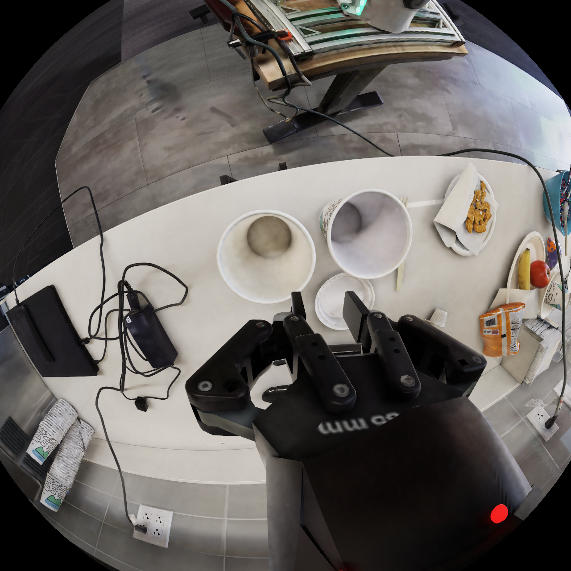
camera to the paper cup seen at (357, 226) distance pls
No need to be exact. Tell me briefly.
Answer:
Roughly 12 inches from the viewpoint.
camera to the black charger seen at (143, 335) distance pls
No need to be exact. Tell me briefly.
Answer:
Roughly 12 inches from the viewpoint.
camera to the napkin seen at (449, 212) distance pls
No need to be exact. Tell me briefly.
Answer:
Roughly 11 inches from the viewpoint.
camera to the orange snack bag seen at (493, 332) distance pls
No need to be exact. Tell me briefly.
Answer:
Roughly 15 inches from the viewpoint.
